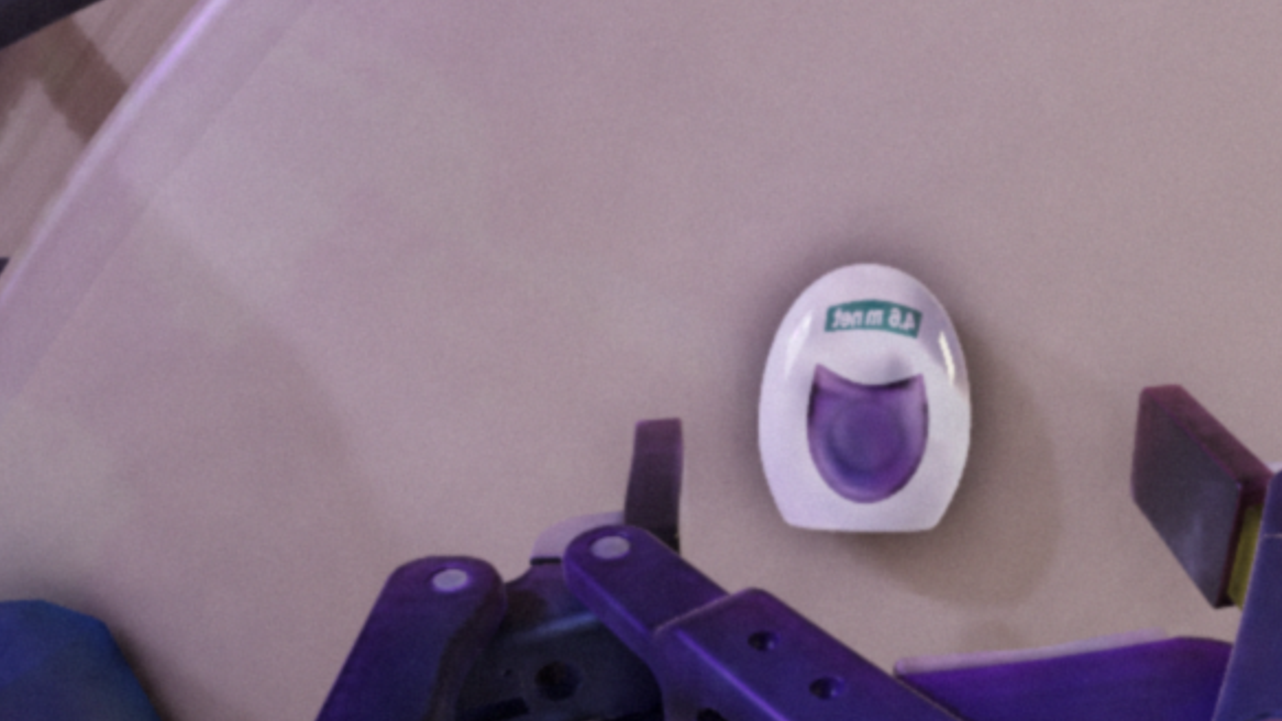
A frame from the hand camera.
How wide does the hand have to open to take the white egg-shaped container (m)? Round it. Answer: About 0.04 m.
